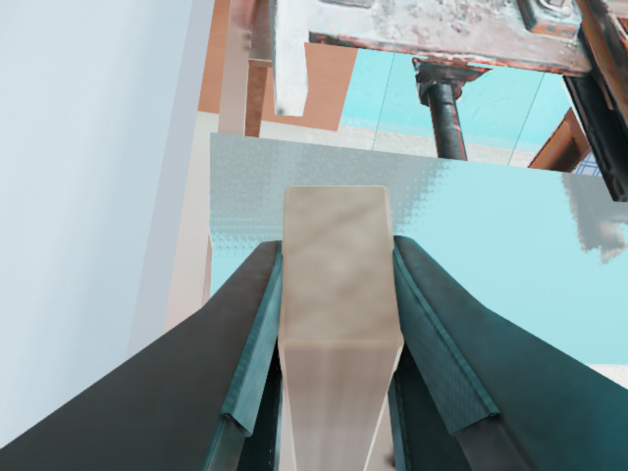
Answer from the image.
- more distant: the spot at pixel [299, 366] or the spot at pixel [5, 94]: the spot at pixel [5, 94]
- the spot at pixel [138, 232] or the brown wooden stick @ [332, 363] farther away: the spot at pixel [138, 232]
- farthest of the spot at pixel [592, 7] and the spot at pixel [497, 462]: the spot at pixel [592, 7]
